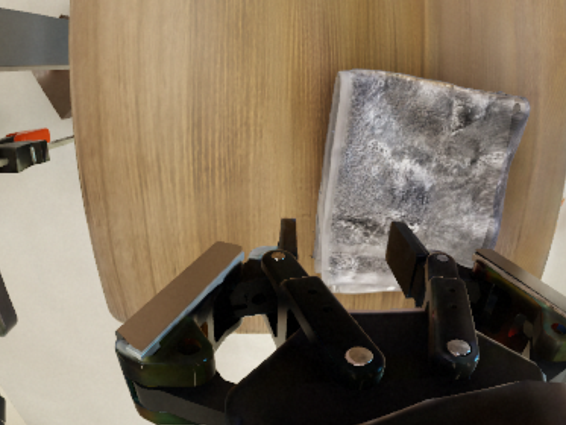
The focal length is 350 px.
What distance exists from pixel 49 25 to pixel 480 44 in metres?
0.526

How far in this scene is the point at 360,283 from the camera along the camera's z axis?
0.274 m

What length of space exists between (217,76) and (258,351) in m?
1.171

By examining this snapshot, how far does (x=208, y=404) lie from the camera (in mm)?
71

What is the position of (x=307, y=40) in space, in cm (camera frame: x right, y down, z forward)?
(1.7, -12.1, 22.3)

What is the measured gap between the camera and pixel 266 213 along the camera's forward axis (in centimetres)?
27.0

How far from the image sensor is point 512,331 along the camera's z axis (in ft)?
0.337

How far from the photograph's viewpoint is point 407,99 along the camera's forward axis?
0.693ft

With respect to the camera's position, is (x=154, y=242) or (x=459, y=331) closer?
(x=459, y=331)

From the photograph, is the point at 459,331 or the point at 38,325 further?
the point at 38,325

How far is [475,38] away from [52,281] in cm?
148.5

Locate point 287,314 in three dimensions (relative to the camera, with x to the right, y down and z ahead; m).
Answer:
(0.001, 0.030, 0.100)

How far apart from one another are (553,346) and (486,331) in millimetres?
40

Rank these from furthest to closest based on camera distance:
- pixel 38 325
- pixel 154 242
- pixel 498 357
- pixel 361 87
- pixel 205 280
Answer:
1. pixel 38 325
2. pixel 154 242
3. pixel 361 87
4. pixel 205 280
5. pixel 498 357

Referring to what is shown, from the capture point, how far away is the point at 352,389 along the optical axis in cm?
6.9

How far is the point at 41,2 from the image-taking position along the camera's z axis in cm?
79.3

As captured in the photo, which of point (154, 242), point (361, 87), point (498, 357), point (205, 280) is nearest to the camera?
point (498, 357)

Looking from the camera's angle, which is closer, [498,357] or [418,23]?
[498,357]

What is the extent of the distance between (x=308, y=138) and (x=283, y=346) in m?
0.188

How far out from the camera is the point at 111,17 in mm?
216

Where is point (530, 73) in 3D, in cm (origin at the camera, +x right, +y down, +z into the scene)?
(21.0, -11.2, 22.4)

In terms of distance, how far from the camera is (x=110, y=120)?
0.805ft

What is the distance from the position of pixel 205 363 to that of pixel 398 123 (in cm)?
20.0
